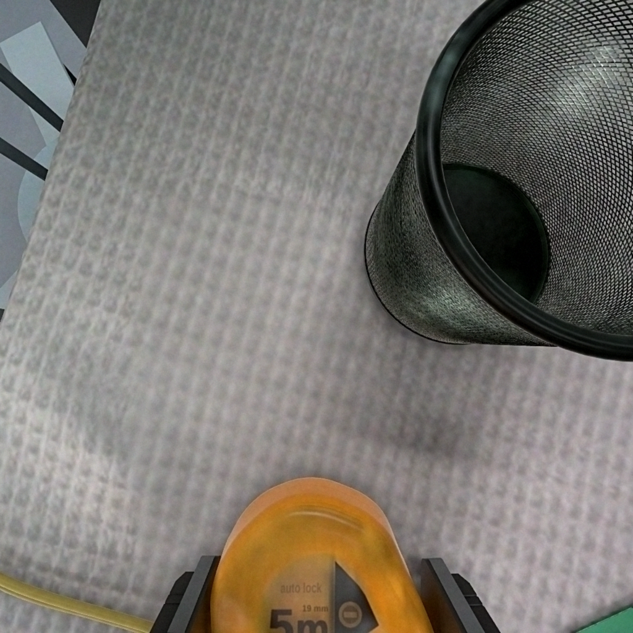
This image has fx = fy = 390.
**Operator check: the black mesh pen holder near (x=492, y=237) left or right of TCP?**
right

**would 50 millimetres of forward travel leave the gripper short of the black mesh pen holder near (x=492, y=237)
(Y/N)**
N

**In the wrist cam, what up/down offset separates the end effector's pointing axis from the black mesh pen holder near (x=492, y=237)? Say it as you would aloud.**
one hundred thirty-four millimetres up

